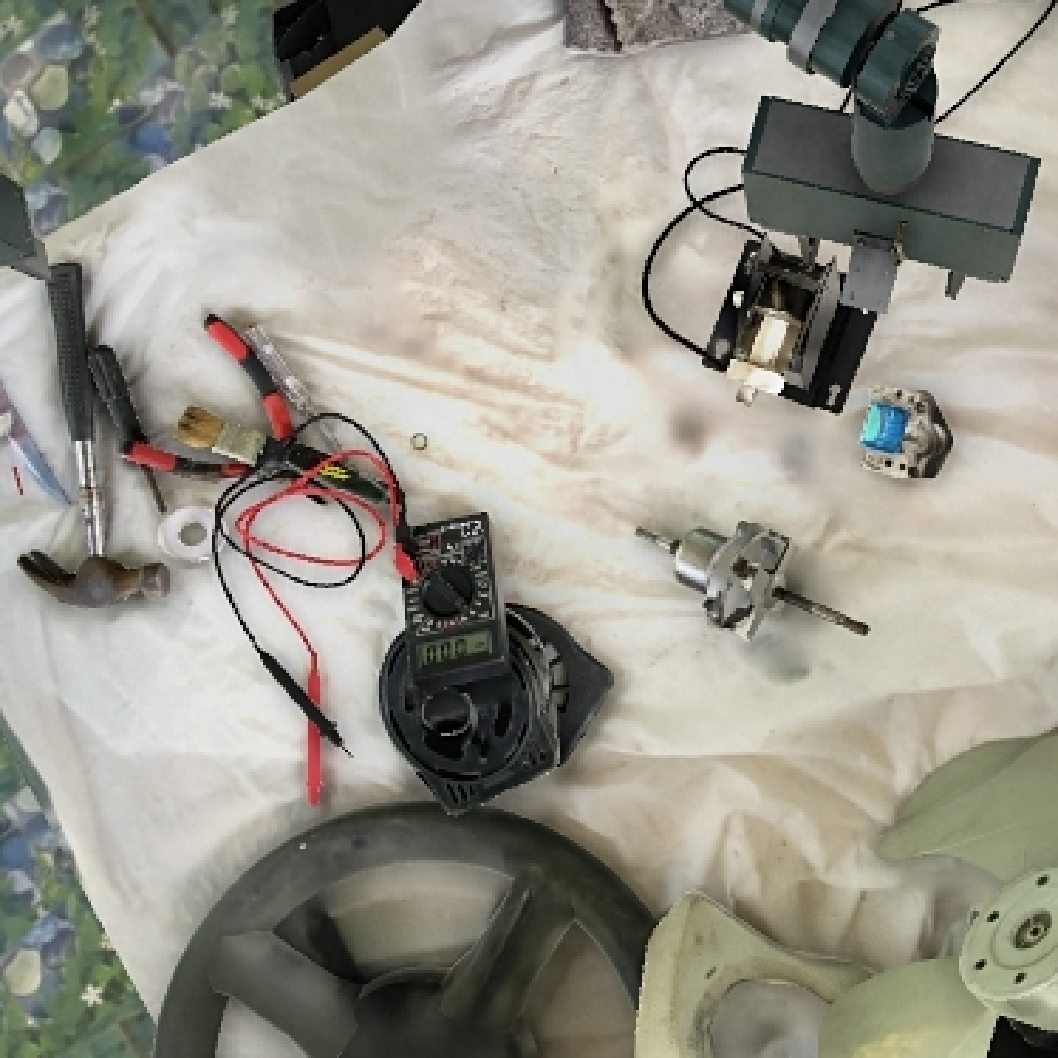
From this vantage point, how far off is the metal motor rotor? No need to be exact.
1.4 m.
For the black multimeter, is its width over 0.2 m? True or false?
False.
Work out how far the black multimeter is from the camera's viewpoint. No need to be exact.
1.4 m.
